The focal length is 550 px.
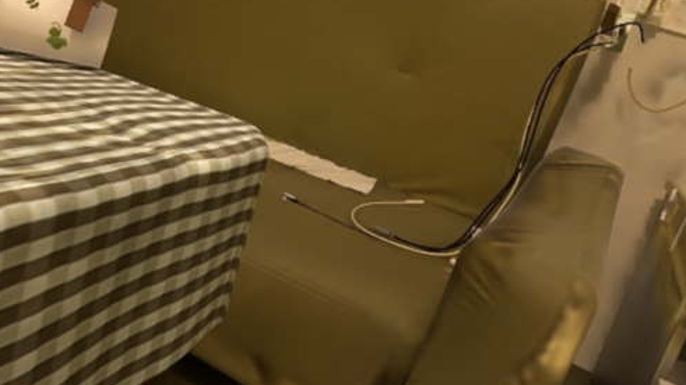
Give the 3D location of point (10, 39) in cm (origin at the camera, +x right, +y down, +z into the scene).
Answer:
(-24.8, -11.4, 39.1)

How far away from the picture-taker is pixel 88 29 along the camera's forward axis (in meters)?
0.406

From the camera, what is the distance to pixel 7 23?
14.97 inches

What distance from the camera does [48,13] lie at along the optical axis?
38.9 cm

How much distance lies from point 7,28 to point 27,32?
0.013 metres

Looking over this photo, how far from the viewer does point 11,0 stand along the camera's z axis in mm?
376

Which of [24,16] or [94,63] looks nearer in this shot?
[24,16]

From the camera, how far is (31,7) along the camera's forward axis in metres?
0.383

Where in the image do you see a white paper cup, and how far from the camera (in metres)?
(31,2), 0.382 metres

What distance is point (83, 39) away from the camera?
407 mm

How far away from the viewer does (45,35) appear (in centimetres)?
39.5

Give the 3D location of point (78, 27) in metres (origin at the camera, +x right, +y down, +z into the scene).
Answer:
(-0.195, -0.123, 0.390)

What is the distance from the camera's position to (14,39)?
391 mm

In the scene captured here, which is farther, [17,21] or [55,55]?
[55,55]

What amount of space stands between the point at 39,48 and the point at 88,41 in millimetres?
36
